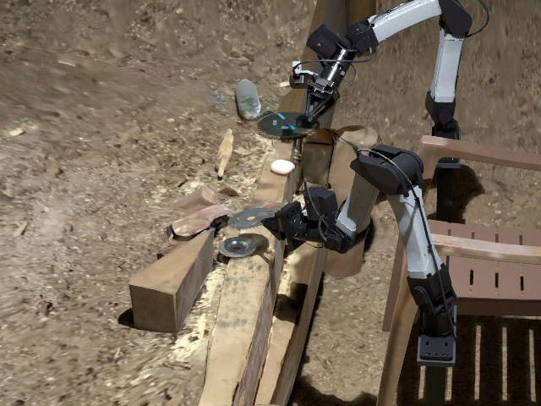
Estimate the camera's range to the pale pink rounded block near [283, 167]. Answer: The scene depth at the pale pink rounded block near [283, 167] is 3.54 m.
Work out how far the brown wooden block near [169, 307] is from the camera's viewpoint. Answer: From the look of it, the brown wooden block near [169, 307] is 2.98 m from the camera.
Estimate the distance from the camera to the spot at [412, 194]. Answer: The distance from the camera to the spot at [412, 194] is 2.79 m.
I'd like the distance from the camera to the spot at [445, 297]. Answer: Relative to the camera, the spot at [445, 297] sits at a depth of 2.90 m.
Distance of the circular saw blade near [262, 215] from the lens? Answer: The z-distance from the camera to the circular saw blade near [262, 215] is 3.19 m.
